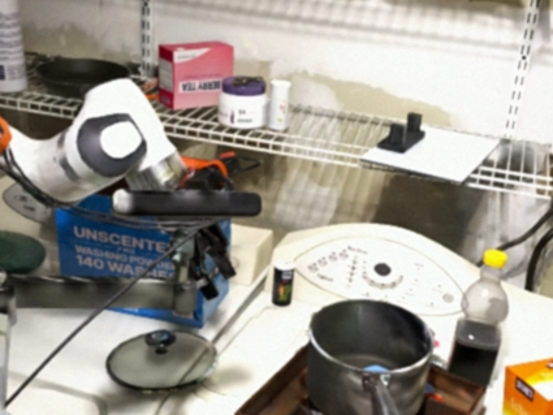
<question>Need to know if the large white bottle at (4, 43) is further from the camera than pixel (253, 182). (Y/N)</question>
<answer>N.</answer>
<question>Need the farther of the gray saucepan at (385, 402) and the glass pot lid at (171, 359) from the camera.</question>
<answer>Probably the glass pot lid.</answer>
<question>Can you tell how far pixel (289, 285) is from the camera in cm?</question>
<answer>Maybe 153 cm.</answer>
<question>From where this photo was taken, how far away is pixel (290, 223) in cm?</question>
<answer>196 cm.</answer>
